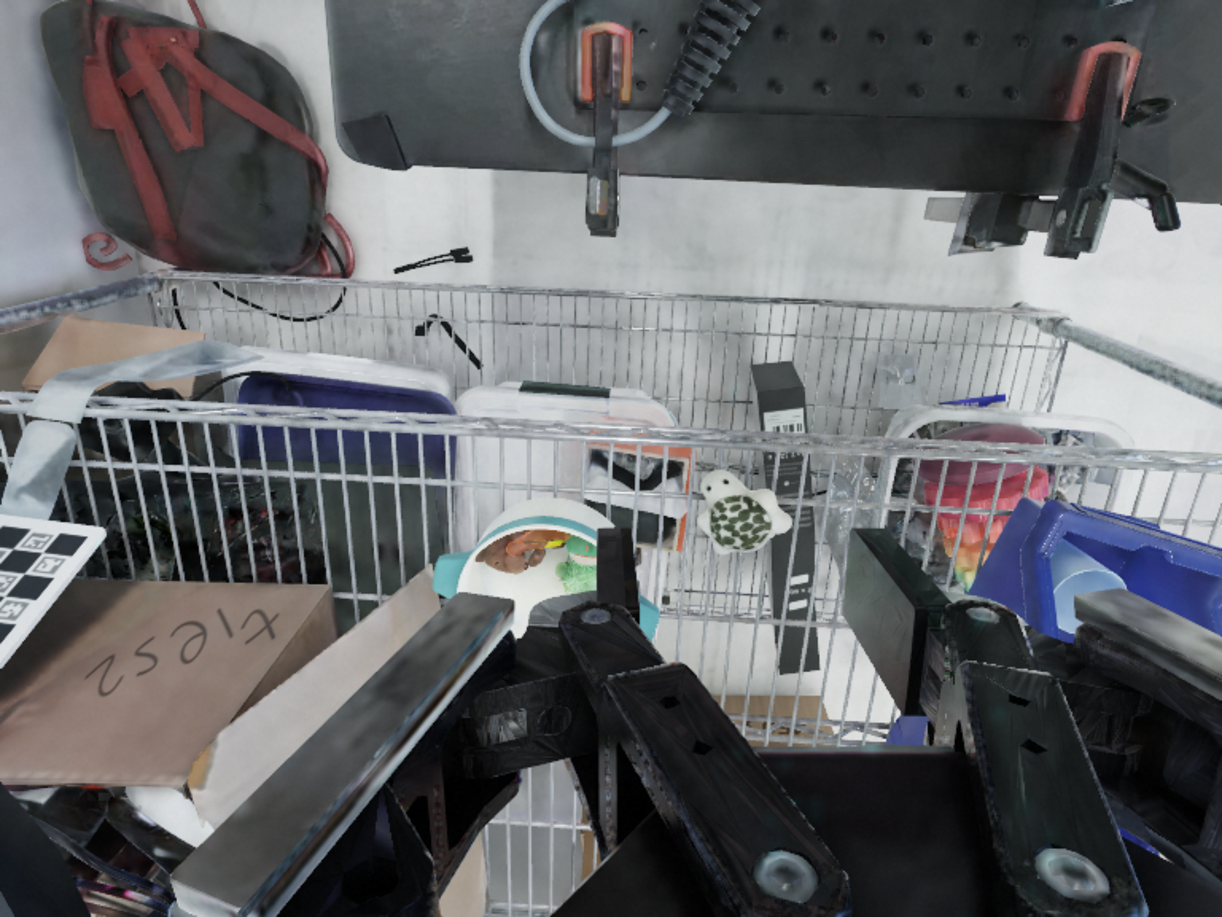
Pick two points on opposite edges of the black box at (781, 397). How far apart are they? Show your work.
Real size ≈ 7.1 cm
Edge pixels: (752, 400), (804, 396)
Size in the image = sqrt((804 - 752)^2 + (400 - 396)^2) = 52 px
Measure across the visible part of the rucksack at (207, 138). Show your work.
Real size ≈ 33.3 cm
Edge pixels: (76, 173), (310, 111)
Size in the image = sqrt((310 - 76)^2 + (173 - 111)^2) = 242 px
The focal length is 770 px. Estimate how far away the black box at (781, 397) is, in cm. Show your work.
Depth = focal length * real size / size in the image = 770 * 7.1 / 52 = 105.1 cm
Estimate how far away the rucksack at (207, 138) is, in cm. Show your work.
Depth = focal length * real size / size in the image = 770 * 33.3 / 242 = 106.0 cm
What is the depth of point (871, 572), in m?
0.151
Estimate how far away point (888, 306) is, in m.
1.084
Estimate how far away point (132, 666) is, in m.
0.517
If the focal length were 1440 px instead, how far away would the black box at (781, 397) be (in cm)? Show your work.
Depth = focal length * real size / size in the image = 1440 * 7.1 / 52 = 196.6 cm
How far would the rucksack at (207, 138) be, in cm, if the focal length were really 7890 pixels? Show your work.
Depth = focal length * real size / size in the image = 7890 * 33.3 / 242 = 1085.7 cm
